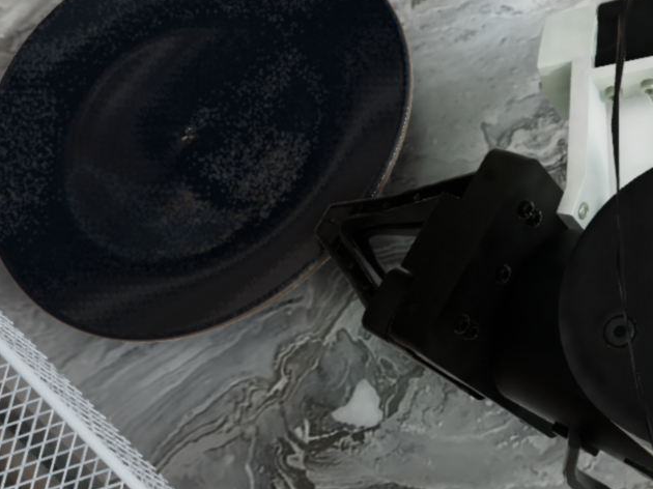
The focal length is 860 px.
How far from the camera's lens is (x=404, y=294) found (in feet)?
0.836

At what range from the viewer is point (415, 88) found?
39.3 centimetres

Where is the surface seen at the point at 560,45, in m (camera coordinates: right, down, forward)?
(0.081, -0.069, 0.298)

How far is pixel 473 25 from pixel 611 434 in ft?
0.718

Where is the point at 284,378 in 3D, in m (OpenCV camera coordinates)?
(-0.018, 0.059, 0.379)

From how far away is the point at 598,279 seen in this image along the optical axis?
0.166 metres

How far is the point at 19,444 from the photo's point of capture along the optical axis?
41.1 cm

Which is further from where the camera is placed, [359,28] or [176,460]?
[176,460]

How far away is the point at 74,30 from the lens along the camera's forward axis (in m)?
0.387

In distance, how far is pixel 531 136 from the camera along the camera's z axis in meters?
0.381

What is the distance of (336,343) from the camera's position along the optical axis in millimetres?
378

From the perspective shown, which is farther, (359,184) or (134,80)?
(134,80)

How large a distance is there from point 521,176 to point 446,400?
0.486 feet

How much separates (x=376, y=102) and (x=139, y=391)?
166mm

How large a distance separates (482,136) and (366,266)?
4.22 inches

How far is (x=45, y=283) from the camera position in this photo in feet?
1.216

